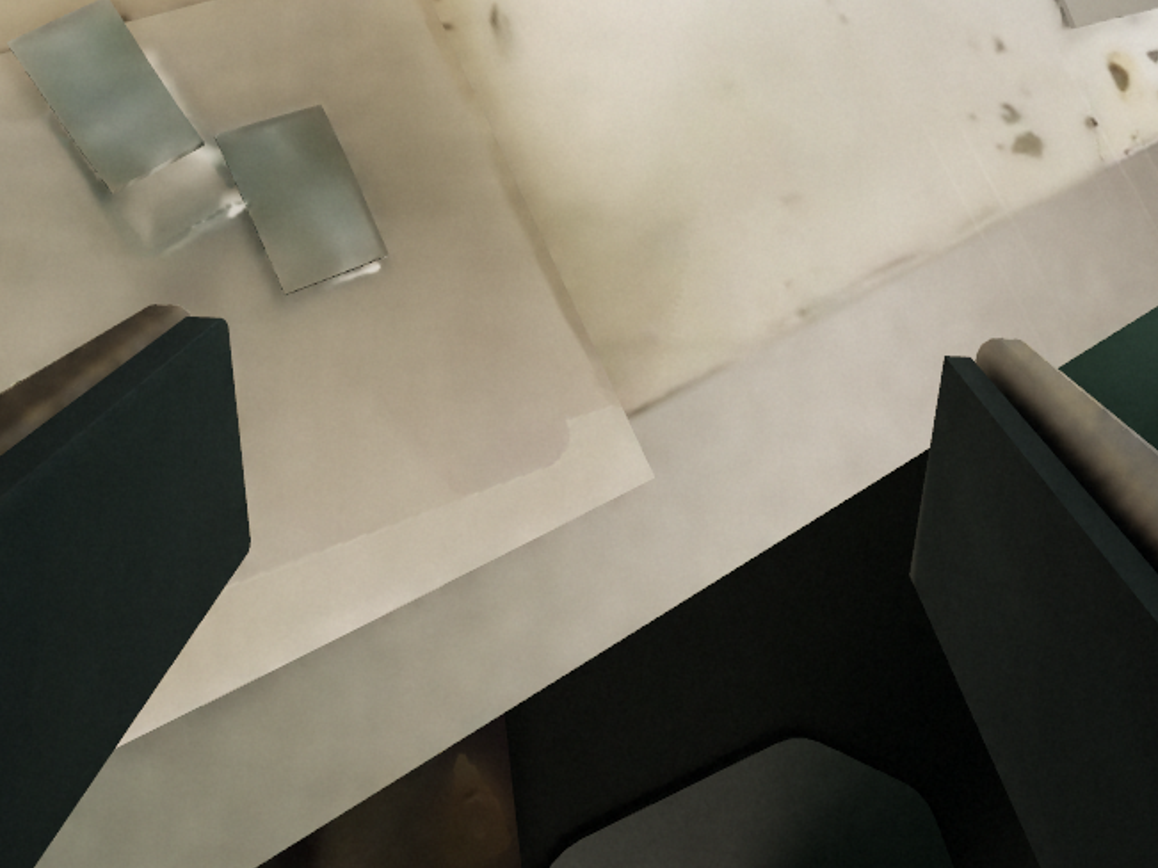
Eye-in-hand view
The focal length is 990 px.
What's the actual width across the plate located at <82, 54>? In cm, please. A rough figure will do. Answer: 2cm
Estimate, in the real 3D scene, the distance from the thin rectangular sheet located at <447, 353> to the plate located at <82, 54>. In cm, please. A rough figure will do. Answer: 8cm
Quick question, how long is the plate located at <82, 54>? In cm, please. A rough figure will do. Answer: 3cm
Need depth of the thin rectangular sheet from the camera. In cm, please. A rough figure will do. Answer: 19cm
